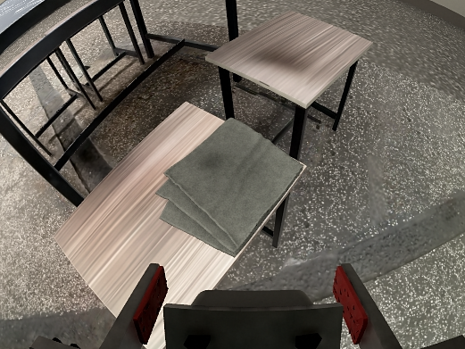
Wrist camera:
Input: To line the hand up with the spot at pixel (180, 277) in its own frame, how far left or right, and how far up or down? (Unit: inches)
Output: Aligning the claw with the spot at pixel (180, 277) in gripper coordinates takes 4.2 in to the left and 6.5 in down.
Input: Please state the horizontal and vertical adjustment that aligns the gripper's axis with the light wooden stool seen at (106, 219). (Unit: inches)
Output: In the tool frame, pointing the fingers straight at the light wooden stool seen at (106, 219) calls for a shift of 10.2 in to the left and 4.0 in down.
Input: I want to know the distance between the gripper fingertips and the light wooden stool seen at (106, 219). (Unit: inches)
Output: Measured from the fingertips, the light wooden stool seen at (106, 219) is 15.9 in away.
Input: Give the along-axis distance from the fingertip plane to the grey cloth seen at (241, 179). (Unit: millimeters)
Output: Depth-wise, along the approach, the grey cloth seen at (241, 179) lies in front of the fingers by 326 mm.
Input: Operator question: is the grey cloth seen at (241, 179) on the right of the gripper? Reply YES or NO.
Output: NO
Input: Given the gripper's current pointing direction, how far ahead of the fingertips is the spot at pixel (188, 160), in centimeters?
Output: Along where the gripper points, the separation between its tips and the spot at pixel (188, 160) is 36.7 cm.
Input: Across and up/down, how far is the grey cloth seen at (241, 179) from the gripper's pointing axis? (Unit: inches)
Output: The in-plane displacement from the gripper axis to the grey cloth seen at (241, 179) amounts to 0.5 in to the left and 1.5 in down.
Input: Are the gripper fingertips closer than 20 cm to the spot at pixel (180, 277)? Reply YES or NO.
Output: NO
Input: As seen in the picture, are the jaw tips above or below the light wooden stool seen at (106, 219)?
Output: In the picture, the jaw tips are below the light wooden stool seen at (106, 219).
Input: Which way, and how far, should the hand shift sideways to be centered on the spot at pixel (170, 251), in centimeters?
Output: To line the gripper up with the spot at pixel (170, 251), it needs to move 12.7 cm to the left.
